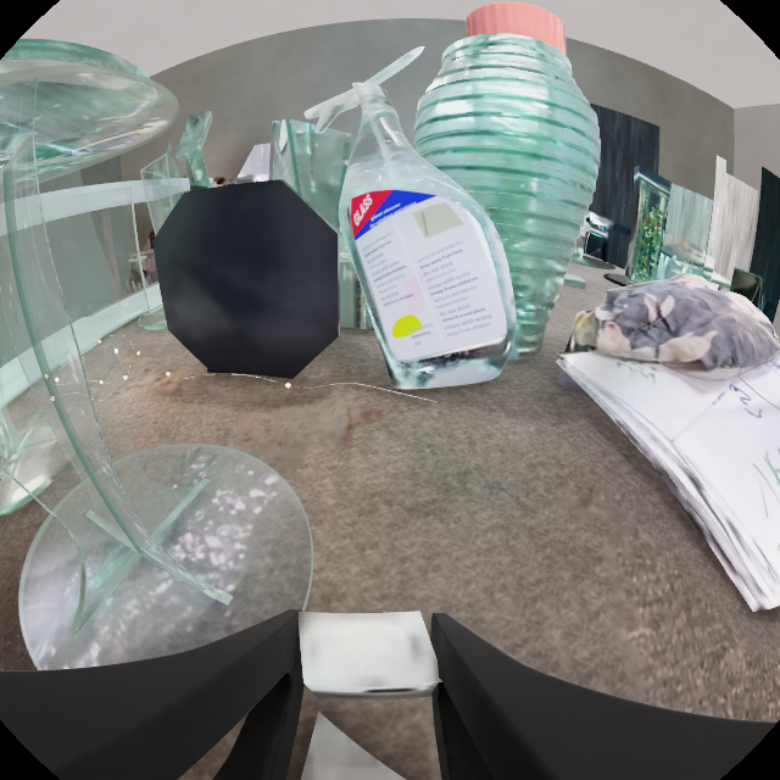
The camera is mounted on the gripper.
In the direction the gripper is pointing, how far off is the grey floral cloth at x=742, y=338? No need to be exact.
3 inches
what in-plane offset gets the end effector aligned with the black octagonal slab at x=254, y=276 in the wrist cam view
No need to be exact.
3 inches left, 5 inches up
Is the clear spray bottle at x=405, y=269 leftwards compared to the claw?
No
What is the up/down distance the TCP must travel in the tool frame to align with the clear spray bottle at x=405, y=269? No need to be exact.
5 inches up
If we only count the gripper's forward direction, how far is the clear spray bottle at x=405, y=269 from the fingertips? No need to be exact.
6 inches
How much left-right adjustment before the fingers are lined up with the grey floral cloth? No need to be exact.
9 inches right
